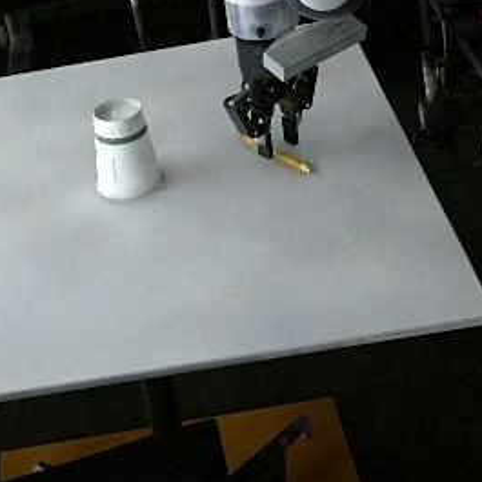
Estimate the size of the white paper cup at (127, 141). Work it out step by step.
Actual size ≈ 13.1 cm
Endpoints: (125, 98), (130, 199)
Size in the image = √((130 − 125)² + (199 − 98)²) = 101 px
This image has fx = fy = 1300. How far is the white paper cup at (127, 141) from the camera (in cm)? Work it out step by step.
Distance = focal length × actual size / size in the image = 1300 × 13.1 / 101 = 168.6 cm
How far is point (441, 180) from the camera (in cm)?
287.7
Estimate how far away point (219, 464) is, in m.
1.579
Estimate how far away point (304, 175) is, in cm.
165.1
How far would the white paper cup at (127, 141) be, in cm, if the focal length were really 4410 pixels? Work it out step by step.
Distance = focal length × actual size / size in the image = 4410 × 13.1 / 101 = 572.0 cm
